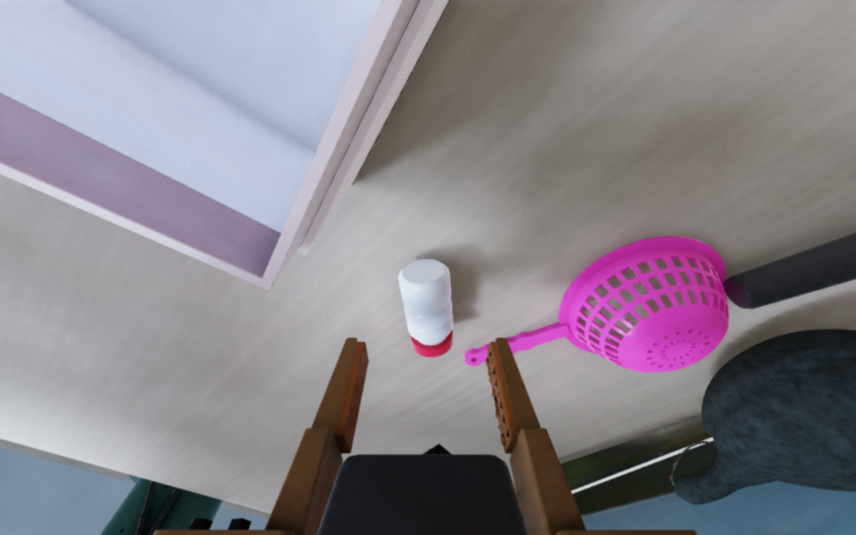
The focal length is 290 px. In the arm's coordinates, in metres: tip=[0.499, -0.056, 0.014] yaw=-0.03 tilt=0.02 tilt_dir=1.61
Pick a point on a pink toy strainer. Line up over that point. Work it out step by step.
Pink toy strainer: at (637, 349)
Going straight down, the gripper lands at: (426, 326)
Offset right in the picture ≈ 0.090 m
Offset up in the picture ≈ -0.005 m
Picture right, in the arm's axes = (cos(yaw), sin(yaw)) = (cos(-0.03), sin(-0.03)) = (1.000, -0.030)
Picture up, in the arm's axes = (-sin(yaw), cos(yaw)) = (0.030, 1.000)
Move = offset right × picture right + offset up × picture up = 0.090 × (1.000, -0.030) + (-0.005) × (0.030, 1.000) = (0.090, -0.008) m
New position = tip + move = (0.499, -0.056) + (0.090, -0.008) = (0.589, -0.064) m
Distance to move = √(0.090² + (-0.008)²) = 0.090 m
Lined up before the move (within 0.02 m)? 0.090 ≥ 0.02, so no
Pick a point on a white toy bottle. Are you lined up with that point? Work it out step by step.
White toy bottle: at (427, 298)
Going straight down, the gripper lands at: (426, 326)
Offset right in the picture ≈ 0.001 m
Offset up in the picture ≈ 0.016 m
Picture right, in the arm's axes = (cos(yaw), sin(yaw)) = (cos(-0.03), sin(-0.03)) = (1.000, -0.030)
Picture up, in the arm's axes = (-sin(yaw), cos(yaw)) = (0.030, 1.000)
Move = offset right × picture right + offset up × picture up = 0.001 × (1.000, -0.030) + 0.016 × (0.030, 1.000) = (0.001, 0.016) m
New position = tip + move = (0.499, -0.056) + (0.001, 0.016) = (0.500, -0.040) m
Distance to move = √(0.001² + 0.016²) = 0.016 m
Lined up (within 0.02 m)? 0.016 < 0.02, so yes
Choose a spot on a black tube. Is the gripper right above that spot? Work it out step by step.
Black tube: at (833, 261)
Going straight down, the gripper lands at: (426, 326)
Offset right in the picture ≈ 0.162 m
Offset up in the picture ≈ 0.029 m
Picture right, in the arm's axes = (cos(yaw), sin(yaw)) = (cos(-0.03), sin(-0.03)) = (1.000, -0.030)
Picture up, in the arm's axes = (-sin(yaw), cos(yaw)) = (0.030, 1.000)
Move = offset right × picture right + offset up × picture up = 0.162 × (1.000, -0.030) + 0.029 × (0.030, 1.000) = (0.163, 0.024) m
New position = tip + move = (0.499, -0.056) + (0.163, 0.024) = (0.662, -0.032) m
Distance to move = √(0.163² + 0.024²) = 0.165 m
Lined up (within 0.02 m)? 0.165 ≥ 0.02, so no
